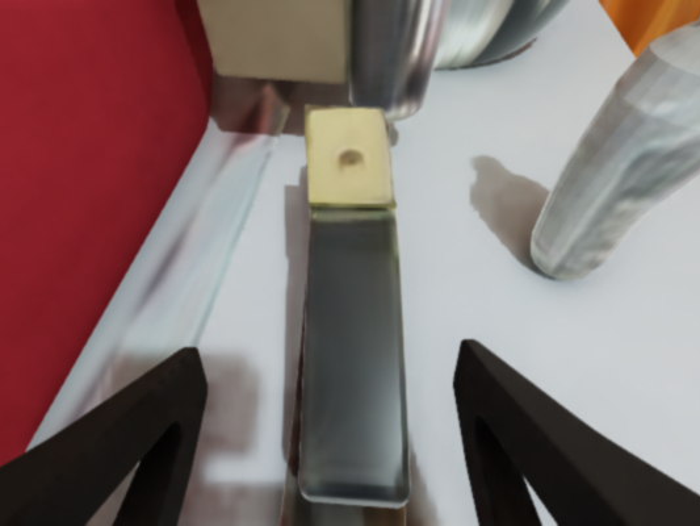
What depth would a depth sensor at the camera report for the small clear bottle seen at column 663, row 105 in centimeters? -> approx. 9.9 cm
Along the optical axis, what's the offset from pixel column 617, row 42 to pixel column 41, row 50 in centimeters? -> approx. -15.6 cm
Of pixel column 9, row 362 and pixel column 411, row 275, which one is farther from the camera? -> pixel column 411, row 275
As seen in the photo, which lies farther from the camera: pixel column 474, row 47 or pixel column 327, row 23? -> pixel column 474, row 47
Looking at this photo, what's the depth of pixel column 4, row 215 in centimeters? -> approx. 11.1 cm
